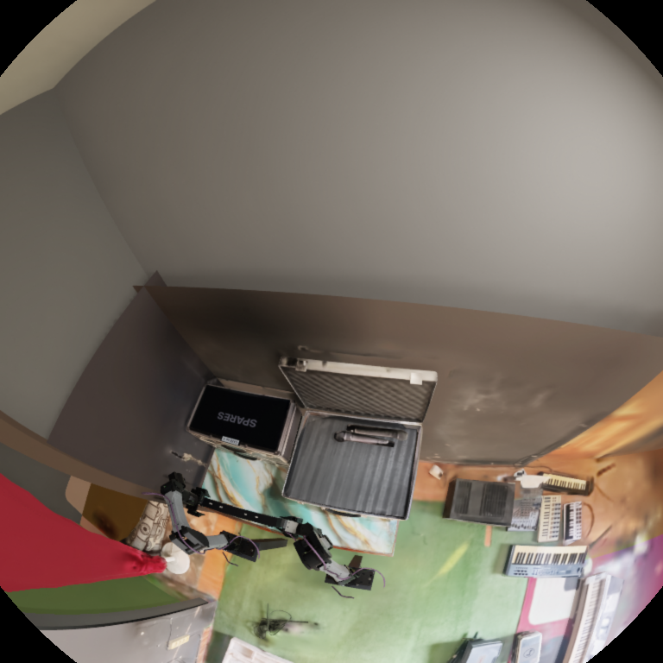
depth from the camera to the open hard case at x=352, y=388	1.02 m
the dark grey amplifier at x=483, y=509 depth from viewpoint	1.44 m
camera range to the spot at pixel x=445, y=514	1.58 m
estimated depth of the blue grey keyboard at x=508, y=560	1.29 m
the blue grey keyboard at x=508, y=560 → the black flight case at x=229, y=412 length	2.11 m
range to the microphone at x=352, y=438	1.18 m
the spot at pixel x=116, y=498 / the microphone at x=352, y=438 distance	2.03 m
